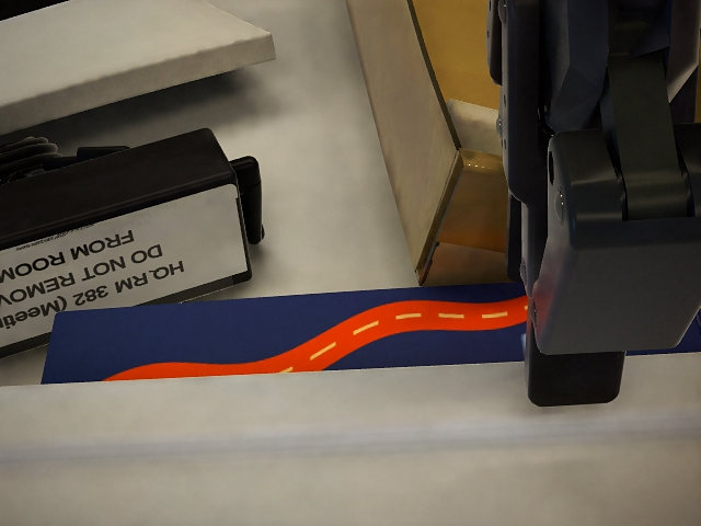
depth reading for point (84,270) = 40.2 cm
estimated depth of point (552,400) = 28.8 cm
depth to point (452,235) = 34.9 cm
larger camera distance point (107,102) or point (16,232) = point (107,102)
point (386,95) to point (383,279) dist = 6.2 cm
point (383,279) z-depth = 43.0 cm
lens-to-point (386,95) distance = 41.6 cm
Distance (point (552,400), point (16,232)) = 18.2 cm
